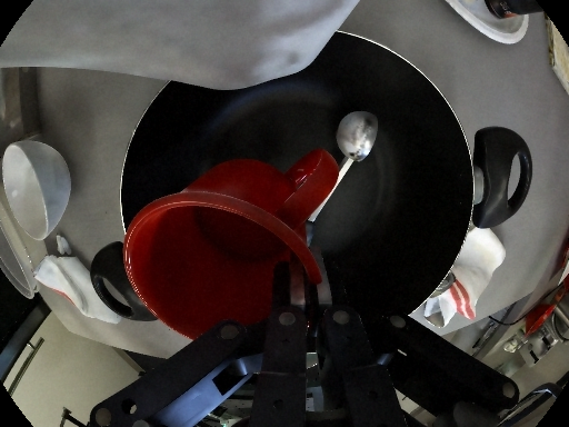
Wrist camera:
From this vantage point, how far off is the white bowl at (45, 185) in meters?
0.146 m

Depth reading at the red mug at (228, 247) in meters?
0.172 m

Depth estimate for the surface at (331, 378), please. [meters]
0.051 m

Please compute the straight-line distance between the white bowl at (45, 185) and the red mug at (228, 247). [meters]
0.226 m

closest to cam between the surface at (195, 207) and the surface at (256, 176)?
the surface at (256, 176)

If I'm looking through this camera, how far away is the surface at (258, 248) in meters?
0.171 m

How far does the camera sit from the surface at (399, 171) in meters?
0.204 m

